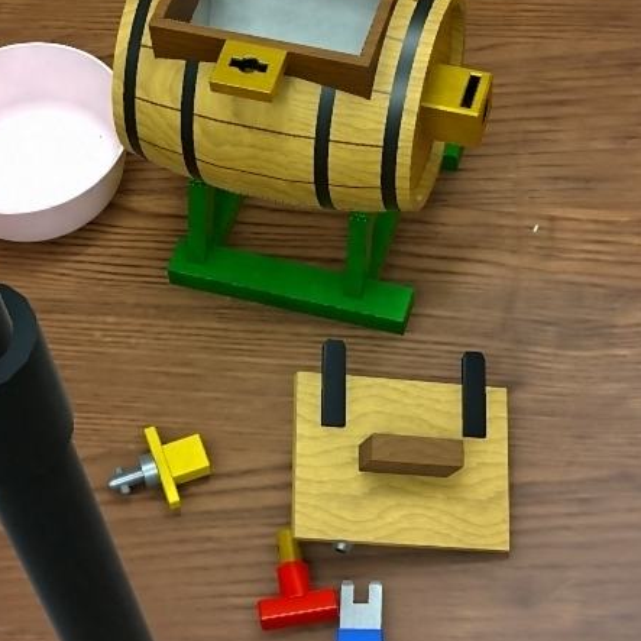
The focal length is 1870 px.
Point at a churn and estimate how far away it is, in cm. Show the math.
Position in the image: (203, 48)
Endpoints: (114, 53), (483, 135)
Size in the image = √((483 - 114)² + (135 - 53)²) = 378 px
True size ≈ 18.4 cm
Depth = focal length × true size / size in the image = 1870 × 18.4 / 378 = 91.0 cm
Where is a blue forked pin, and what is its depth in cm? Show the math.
Position in the image: (359, 618)
Endpoints: (337, 631), (383, 631)
Size in the image = 383 - 337 = 46 px
True size ≈ 2.2 cm
Depth = focal length × true size / size in the image = 1870 × 2.2 / 46 = 89.4 cm
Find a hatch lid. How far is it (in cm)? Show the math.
Position in the image: (415, 488)
Endpoints: (293, 438), (507, 451)
Size in the image = √((507 - 293)² + (451 - 438)²) = 214 px
True size ≈ 10.9 cm
Depth = focal length × true size / size in the image = 1870 × 10.9 / 214 = 95.2 cm
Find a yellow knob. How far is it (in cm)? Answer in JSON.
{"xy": [165, 473], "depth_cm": 94.0}
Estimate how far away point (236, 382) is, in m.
0.985
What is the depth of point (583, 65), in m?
1.085
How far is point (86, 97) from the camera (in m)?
1.073
